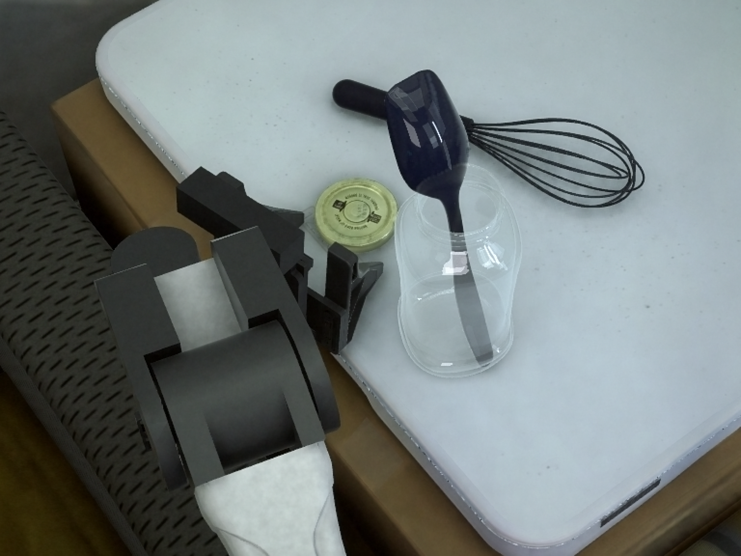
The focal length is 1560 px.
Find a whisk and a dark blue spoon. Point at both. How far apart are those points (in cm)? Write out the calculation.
Whisk: pixel (468, 123), depth ≈ 123.1 cm
Dark blue spoon: pixel (428, 133), depth ≈ 99.3 cm
Gap in the image plane ≈ 5.0 cm
Depth gap = 123.1 − 99.3 = 23.8 cm
Distance = √(gap in the image plane² + depth gap²) = √(5.0² + 23.8²) = 24.3 cm
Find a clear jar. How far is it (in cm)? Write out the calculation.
Location: (459, 343)
Opposite edges: (399, 272), (518, 268)
Apparent size = √((518 − 399)² + (272 − 268)²) = 119 px
True size ≈ 8.1 cm
Distance = focal length × true size ÷ apparent size = 1560 × 8.1 ÷ 119 = 106.2 cm
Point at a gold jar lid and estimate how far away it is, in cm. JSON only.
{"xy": [369, 228], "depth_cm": 120.5}
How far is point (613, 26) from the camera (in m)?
1.325
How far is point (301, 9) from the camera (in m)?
1.345
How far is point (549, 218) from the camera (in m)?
1.218
